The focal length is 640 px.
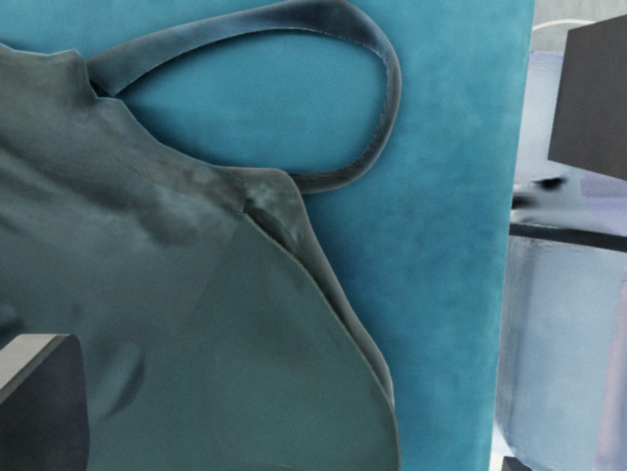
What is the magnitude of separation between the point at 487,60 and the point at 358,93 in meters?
0.078

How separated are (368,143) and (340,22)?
0.072 m

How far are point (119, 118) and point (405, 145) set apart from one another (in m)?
0.166

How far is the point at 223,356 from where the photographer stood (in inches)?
13.10

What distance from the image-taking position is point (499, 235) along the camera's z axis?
398mm

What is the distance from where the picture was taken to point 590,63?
0.627 meters

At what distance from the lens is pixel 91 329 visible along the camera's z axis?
329mm

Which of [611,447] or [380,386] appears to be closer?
[380,386]

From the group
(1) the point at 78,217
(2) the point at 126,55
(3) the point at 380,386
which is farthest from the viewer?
(2) the point at 126,55

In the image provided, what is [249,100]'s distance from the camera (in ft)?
1.252

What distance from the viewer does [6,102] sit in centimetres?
32.5

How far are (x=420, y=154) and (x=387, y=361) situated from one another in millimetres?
134

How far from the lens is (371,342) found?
0.372 m

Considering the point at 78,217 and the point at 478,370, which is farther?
the point at 478,370

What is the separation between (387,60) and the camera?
1.181 feet

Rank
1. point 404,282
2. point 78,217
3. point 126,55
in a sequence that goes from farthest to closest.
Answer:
point 404,282 > point 126,55 > point 78,217

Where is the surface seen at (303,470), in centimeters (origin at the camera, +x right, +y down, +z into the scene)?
(-0.6, 12.8, 35.0)

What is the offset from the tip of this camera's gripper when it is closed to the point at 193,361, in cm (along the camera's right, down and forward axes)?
(-7.2, 4.3, 23.4)

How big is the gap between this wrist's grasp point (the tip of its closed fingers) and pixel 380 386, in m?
0.254

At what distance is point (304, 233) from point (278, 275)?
0.088 ft

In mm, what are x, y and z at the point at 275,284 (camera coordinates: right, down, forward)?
(-19, 25, 327)

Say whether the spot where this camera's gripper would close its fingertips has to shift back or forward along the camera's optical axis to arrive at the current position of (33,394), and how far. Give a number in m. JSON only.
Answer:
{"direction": "back", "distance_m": 0.023}

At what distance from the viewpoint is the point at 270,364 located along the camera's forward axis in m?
0.336

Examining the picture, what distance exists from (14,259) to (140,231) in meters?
0.066

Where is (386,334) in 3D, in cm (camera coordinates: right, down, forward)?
(4.7, 6.3, 41.2)

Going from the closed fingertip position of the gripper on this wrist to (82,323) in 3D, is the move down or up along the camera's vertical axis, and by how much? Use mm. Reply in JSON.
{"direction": "down", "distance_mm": 23}
